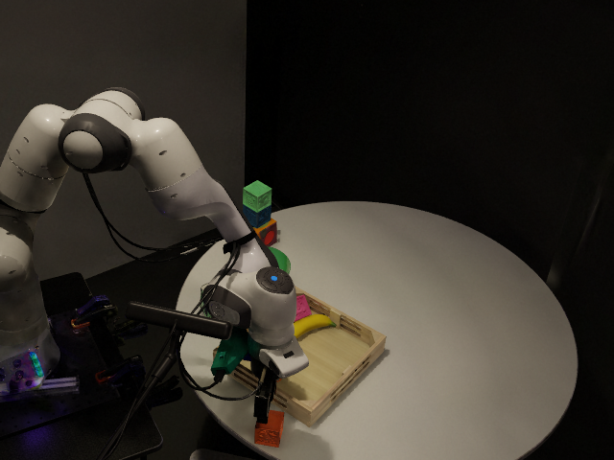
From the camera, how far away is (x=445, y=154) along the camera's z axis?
105.45 inches

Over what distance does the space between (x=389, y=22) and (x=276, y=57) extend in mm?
695

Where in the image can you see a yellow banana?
[322, 322]

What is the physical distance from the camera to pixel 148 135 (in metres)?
1.46

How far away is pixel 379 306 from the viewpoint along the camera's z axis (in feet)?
7.13

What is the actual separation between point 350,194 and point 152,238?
817 mm

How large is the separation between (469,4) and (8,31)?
1371 millimetres

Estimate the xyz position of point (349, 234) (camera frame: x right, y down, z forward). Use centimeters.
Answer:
(12.1, 1.2, 240.1)

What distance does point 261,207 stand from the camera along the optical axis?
2238 millimetres

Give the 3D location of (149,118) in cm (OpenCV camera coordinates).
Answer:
(-56.8, -40.2, 304.6)

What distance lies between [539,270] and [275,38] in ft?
4.51

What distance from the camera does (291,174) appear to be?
3.49 metres

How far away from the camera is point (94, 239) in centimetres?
318.2

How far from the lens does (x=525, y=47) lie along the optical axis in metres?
2.28

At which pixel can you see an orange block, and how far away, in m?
(271, 433), 1.778 m

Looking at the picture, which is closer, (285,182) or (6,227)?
(6,227)

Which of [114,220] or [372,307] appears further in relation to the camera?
[114,220]

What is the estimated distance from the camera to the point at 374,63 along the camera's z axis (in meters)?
2.82

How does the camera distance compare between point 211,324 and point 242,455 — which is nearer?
point 211,324

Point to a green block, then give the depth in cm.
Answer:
(258,202), 221.9 cm
